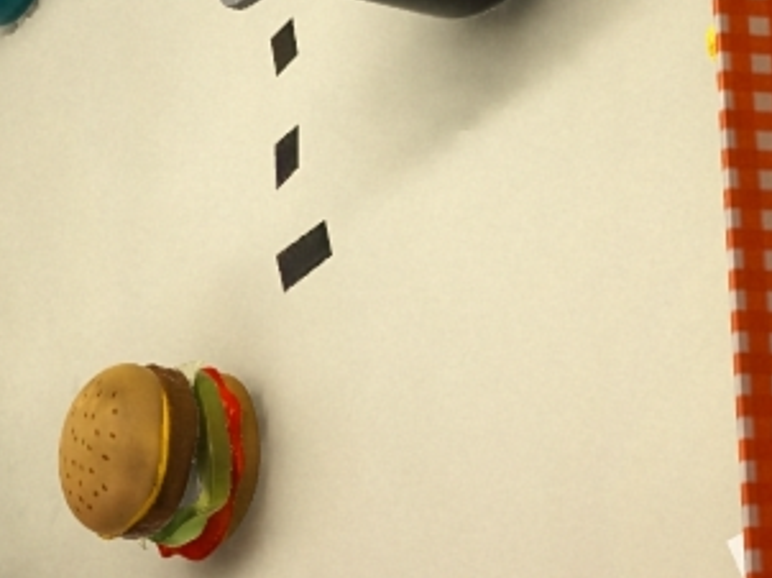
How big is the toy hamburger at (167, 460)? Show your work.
True span ≈ 7.7 cm
Edges: (59, 460), (260, 460)
Span in the image = 260 - 59 = 201 px
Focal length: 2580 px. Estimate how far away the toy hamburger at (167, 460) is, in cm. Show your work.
Distance from the camera = focal length * true span / span in the image = 2580 * 7.7 / 201 = 98.8 cm
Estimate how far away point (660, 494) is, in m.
0.791
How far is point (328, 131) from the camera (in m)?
1.016
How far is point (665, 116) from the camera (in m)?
0.834
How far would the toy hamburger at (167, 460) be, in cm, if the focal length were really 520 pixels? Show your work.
Distance from the camera = focal length * true span / span in the image = 520 * 7.7 / 201 = 19.9 cm
